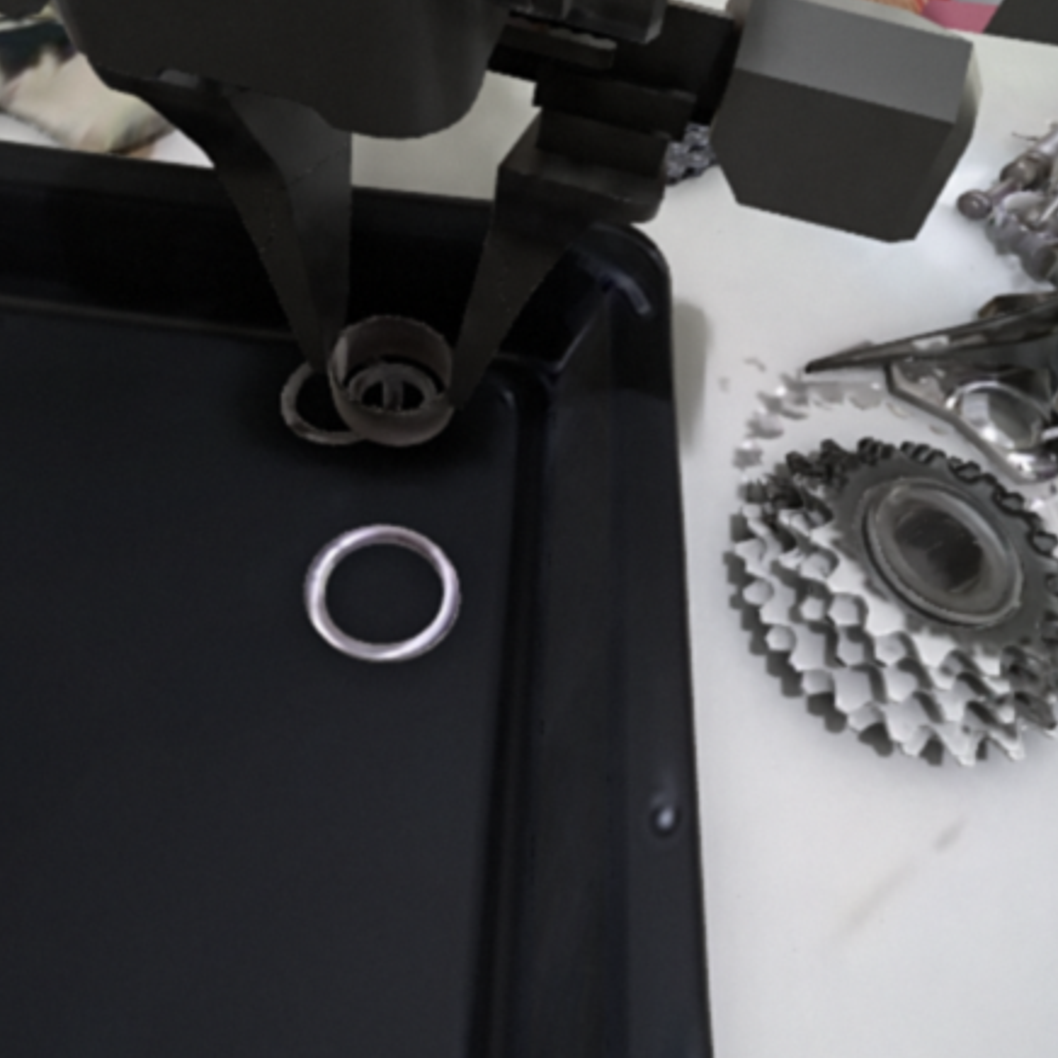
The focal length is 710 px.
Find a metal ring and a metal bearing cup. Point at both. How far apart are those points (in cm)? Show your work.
Metal ring: pixel (411, 649), depth: about 16.7 cm
Metal bearing cup: pixel (435, 411), depth: about 18.2 cm
Gap across the image: about 5.8 cm
Depth gap = 18.2 - 16.7 = 1.5 cm
Straight-line distance = sqrt(gap across the image^2 + depth gap^2) = sqrt(5.8^2 + 1.5^2) = 6.0 cm
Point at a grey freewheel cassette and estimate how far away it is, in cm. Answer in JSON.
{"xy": [896, 561], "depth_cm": 17.1}
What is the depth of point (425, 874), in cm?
14.9
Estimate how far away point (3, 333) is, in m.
0.206
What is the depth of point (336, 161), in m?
0.167
